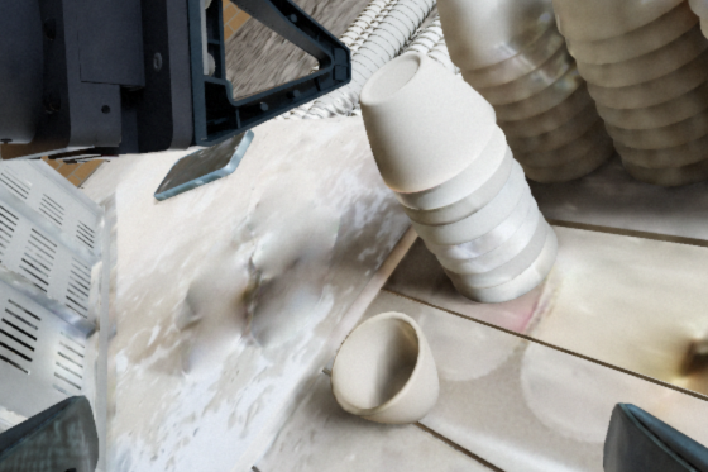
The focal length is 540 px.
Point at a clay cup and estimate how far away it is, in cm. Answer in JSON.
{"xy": [391, 373], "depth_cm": 32.4}
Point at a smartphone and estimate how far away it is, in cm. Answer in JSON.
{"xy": [220, 162], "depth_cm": 68.6}
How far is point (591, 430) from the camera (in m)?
0.245
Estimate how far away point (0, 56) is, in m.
0.149
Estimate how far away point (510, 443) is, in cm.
26.3
